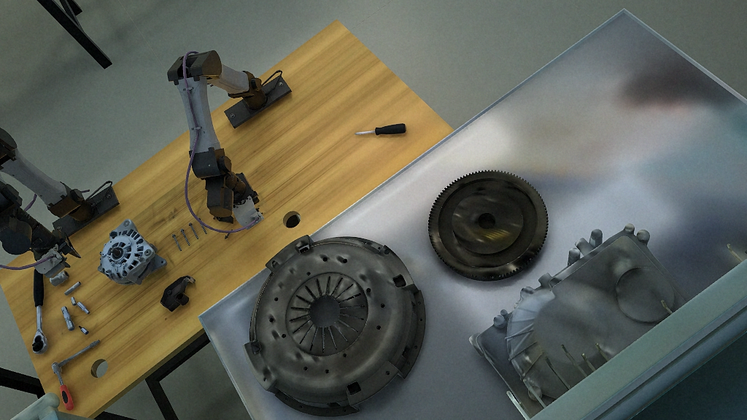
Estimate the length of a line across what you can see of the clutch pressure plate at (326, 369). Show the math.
Real span ~ 42.7 cm
Edge pixels: (312, 415), (362, 238)
Apparent span = sqrt((362 - 312)**2 + (415 - 238)**2) = 184 px
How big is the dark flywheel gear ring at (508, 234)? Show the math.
Real span ~ 27.6 cm
Edge pixels: (428, 225), (546, 225)
Apparent span = 546 - 428 = 118 px
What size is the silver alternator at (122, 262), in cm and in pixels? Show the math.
Real span ~ 14.6 cm
Edge pixels: (107, 277), (146, 241)
Apparent span = sqrt((146 - 107)**2 + (277 - 241)**2) = 53 px
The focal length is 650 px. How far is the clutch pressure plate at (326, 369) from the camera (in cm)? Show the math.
Distance from the camera = focal length * real span / apparent span = 650 * 42.7 / 184 = 150.8 cm
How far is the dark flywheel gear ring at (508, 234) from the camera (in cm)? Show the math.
Distance from the camera = focal length * real span / apparent span = 650 * 27.6 / 118 = 152.0 cm
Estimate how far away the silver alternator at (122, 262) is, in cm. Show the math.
Distance from the camera = focal length * real span / apparent span = 650 * 14.6 / 53 = 179.1 cm
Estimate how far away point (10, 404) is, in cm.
263.9
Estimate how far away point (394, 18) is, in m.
3.02
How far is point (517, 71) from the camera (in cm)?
273.1
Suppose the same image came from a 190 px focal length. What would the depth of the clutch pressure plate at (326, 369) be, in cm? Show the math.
Distance from the camera = focal length * real span / apparent span = 190 * 42.7 / 184 = 44.1 cm
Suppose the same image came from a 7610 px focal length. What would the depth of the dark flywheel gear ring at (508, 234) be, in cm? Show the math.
Distance from the camera = focal length * real span / apparent span = 7610 * 27.6 / 118 = 1780.0 cm
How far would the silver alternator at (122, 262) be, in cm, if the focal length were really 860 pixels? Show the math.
Distance from the camera = focal length * real span / apparent span = 860 * 14.6 / 53 = 236.9 cm
